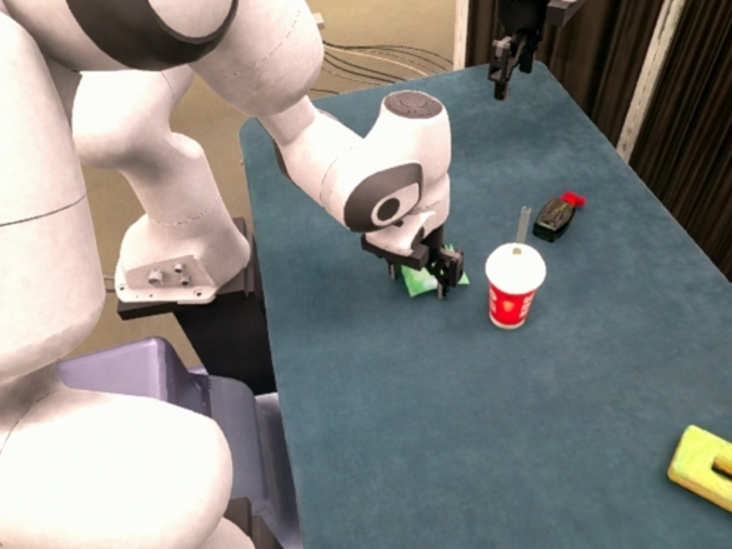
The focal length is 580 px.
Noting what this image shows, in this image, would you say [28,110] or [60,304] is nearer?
[28,110]

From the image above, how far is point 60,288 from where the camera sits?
334 millimetres

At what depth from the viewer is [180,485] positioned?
0.362 metres

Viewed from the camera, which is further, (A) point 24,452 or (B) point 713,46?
(B) point 713,46

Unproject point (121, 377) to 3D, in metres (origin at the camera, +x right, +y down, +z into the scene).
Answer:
(-0.349, 0.146, 0.843)

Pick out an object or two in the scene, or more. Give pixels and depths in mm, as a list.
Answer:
- black bottle [545, 225]: 953 mm

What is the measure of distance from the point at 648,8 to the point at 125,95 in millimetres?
1221

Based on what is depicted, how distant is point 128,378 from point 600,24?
1.251 meters

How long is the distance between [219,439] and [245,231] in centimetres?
67.4

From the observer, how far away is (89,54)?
0.327m

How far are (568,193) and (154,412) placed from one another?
2.683 ft

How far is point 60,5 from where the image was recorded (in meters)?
0.299

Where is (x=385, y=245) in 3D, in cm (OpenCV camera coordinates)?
(2.5, -3.7, 74.8)

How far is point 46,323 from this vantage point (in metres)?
0.332

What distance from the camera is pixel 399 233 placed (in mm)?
744

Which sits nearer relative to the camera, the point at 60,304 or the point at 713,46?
the point at 60,304

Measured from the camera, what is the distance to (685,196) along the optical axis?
1475 mm

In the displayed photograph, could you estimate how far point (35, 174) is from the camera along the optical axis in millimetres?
309
